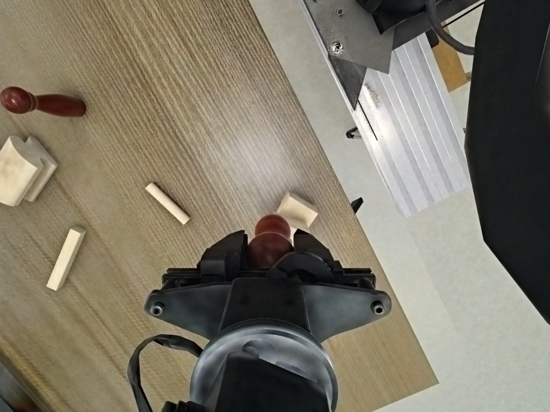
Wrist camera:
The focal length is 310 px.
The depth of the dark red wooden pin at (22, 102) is 204 millimeters.
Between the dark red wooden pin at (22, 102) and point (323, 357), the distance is 246 millimeters.
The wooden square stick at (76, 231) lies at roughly 289 millimeters from the camera.
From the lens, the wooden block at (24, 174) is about 258 millimeters away.
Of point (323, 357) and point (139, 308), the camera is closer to point (323, 357).
